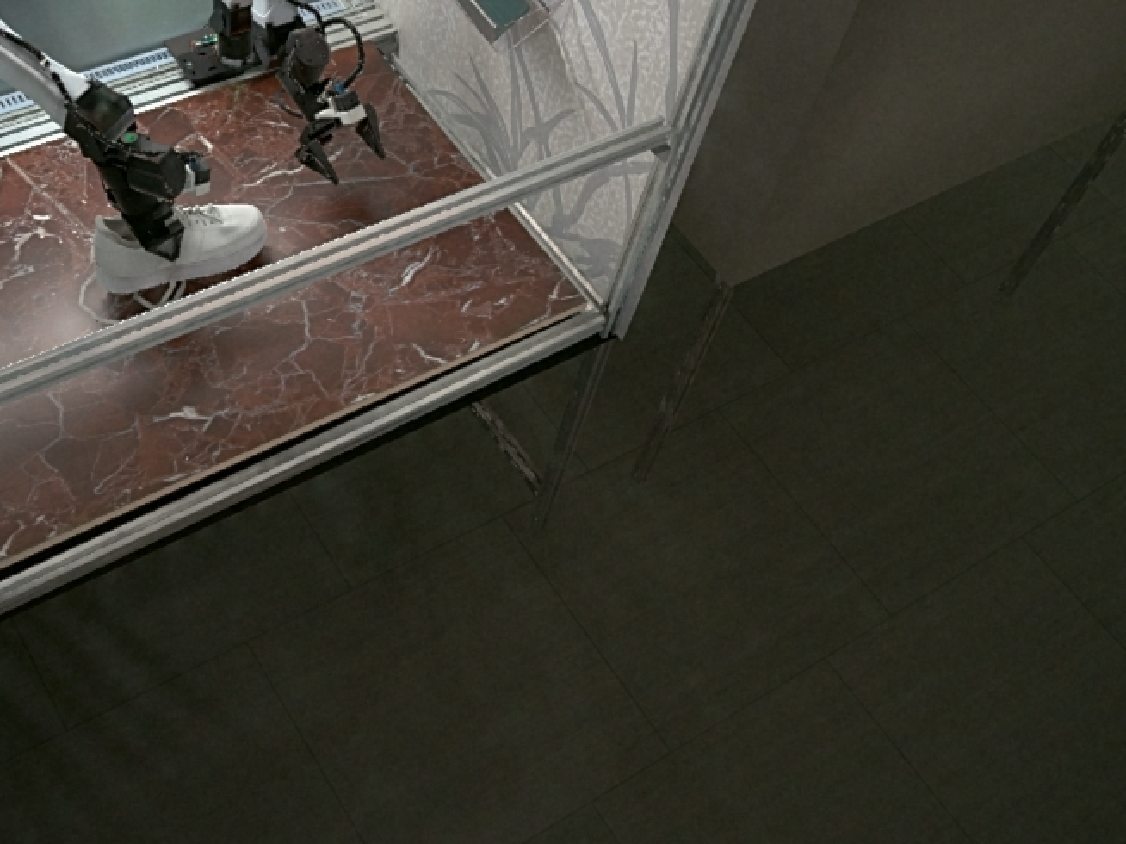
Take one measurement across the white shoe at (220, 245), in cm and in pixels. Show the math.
Real size ≈ 10.4 cm
Edges: (218, 205), (222, 271)
Apparent size = sqrt((222 - 218)^2 + (271 - 205)^2) = 66 px
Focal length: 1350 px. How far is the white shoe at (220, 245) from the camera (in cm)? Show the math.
Depth = focal length * real size / apparent size = 1350 * 10.4 / 66 = 212.7 cm
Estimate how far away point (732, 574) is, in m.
2.857
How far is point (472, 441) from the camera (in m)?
2.961
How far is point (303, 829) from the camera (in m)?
2.434
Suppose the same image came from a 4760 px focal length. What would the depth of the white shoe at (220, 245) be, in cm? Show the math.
Depth = focal length * real size / apparent size = 4760 * 10.4 / 66 = 750.1 cm
